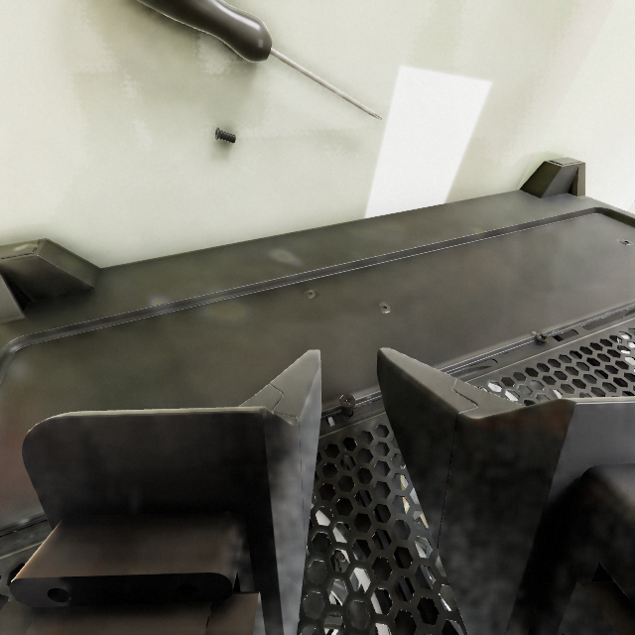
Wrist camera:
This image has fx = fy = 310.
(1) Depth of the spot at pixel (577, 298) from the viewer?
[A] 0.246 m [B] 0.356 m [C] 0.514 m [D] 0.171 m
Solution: D
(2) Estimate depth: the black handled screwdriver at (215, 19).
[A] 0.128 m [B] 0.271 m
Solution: A
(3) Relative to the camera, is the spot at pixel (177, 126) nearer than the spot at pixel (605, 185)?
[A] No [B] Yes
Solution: B
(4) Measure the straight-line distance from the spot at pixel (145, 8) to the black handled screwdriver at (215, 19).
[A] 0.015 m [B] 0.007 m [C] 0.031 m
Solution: C
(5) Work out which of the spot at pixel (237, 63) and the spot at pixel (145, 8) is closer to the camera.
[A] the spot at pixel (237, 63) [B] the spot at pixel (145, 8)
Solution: B
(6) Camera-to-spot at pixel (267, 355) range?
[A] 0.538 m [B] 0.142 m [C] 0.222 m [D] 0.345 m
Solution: B
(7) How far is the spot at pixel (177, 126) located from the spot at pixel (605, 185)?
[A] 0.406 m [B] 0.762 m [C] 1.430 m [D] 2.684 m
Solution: A
